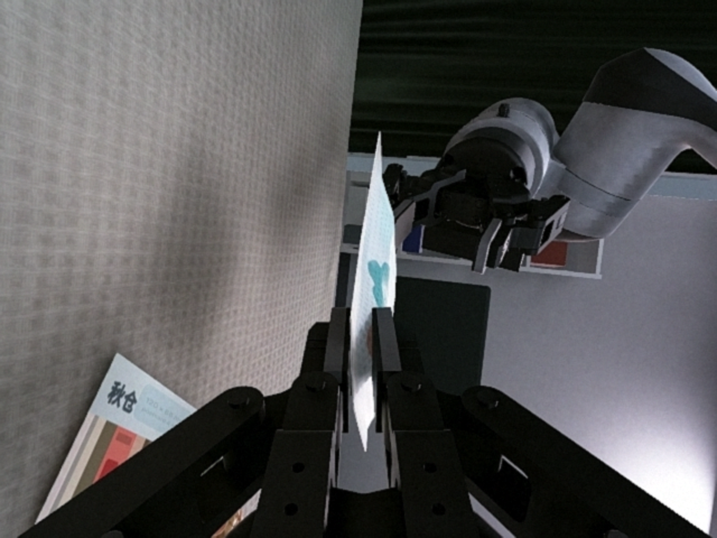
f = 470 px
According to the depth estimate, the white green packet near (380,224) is 17.7cm from the camera.
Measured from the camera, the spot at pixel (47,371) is 18.0cm away.
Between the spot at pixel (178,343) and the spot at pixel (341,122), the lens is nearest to the spot at pixel (178,343).
